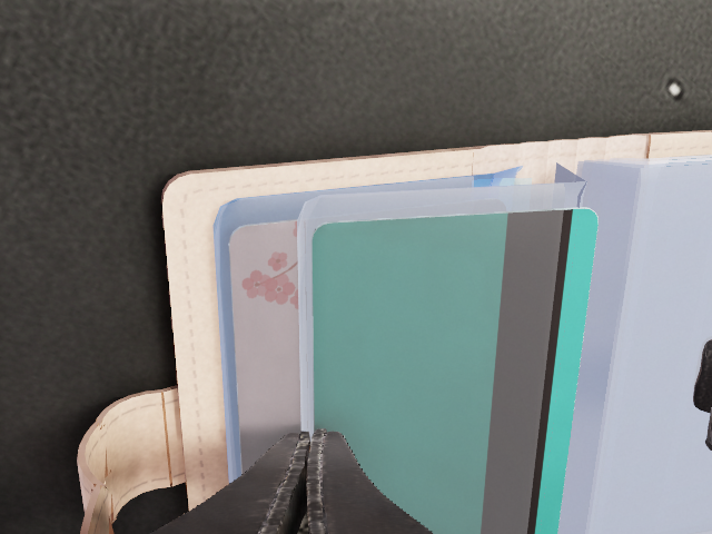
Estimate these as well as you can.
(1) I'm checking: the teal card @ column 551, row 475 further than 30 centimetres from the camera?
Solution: No.
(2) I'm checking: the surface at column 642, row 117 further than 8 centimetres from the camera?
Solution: Yes.
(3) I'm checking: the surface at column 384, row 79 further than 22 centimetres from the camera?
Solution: No.
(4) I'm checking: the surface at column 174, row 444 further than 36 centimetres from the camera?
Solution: No.
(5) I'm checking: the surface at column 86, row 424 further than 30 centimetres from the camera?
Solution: No.
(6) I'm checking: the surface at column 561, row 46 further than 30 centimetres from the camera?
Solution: No.
